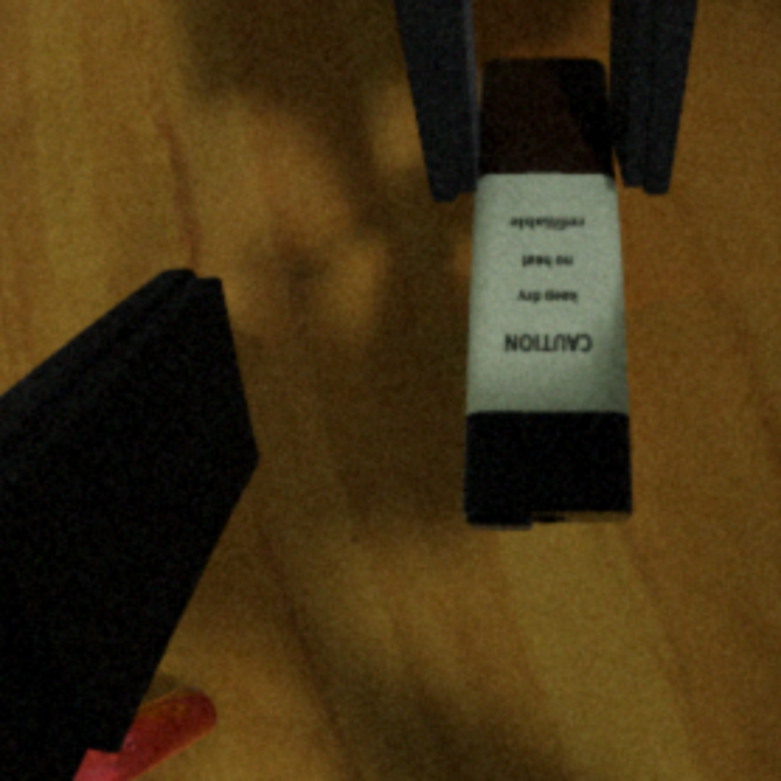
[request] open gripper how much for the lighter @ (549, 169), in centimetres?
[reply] 2.3 cm
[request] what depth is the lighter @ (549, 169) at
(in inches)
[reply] 4.7 in
